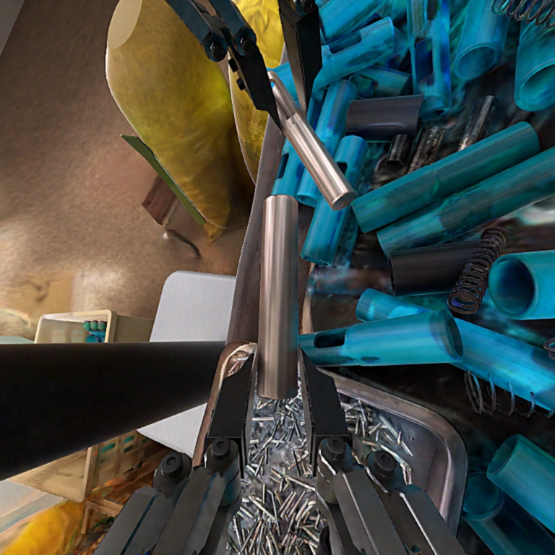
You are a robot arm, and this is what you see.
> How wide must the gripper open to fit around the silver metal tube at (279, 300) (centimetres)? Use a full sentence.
A grasp on the silver metal tube at (279, 300) requires a jaw opening of about 2 cm.
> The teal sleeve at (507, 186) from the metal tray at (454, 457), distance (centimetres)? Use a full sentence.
As the crow flies, the teal sleeve at (507, 186) to the metal tray at (454, 457) is 17 cm.
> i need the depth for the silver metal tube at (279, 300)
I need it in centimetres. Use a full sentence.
Seen from the camera, the silver metal tube at (279, 300) lies at a depth of 13 cm.
